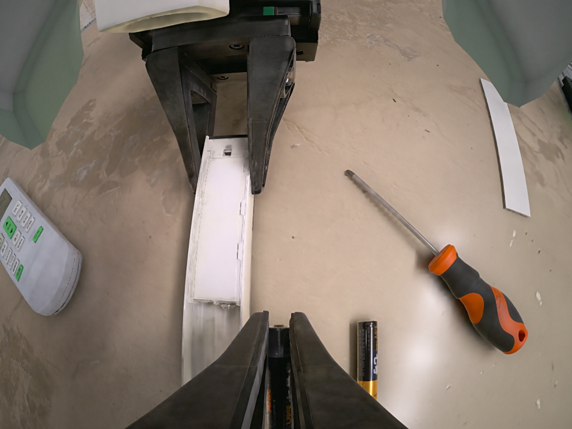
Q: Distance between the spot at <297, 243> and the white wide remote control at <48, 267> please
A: About 157 mm, straight-line.
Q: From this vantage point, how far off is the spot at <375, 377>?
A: I'd say 112 mm.
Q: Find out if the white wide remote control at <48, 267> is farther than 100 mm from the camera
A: Yes
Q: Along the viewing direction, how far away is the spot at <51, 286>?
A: Looks like 119 mm.
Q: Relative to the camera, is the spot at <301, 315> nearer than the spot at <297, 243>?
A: Yes
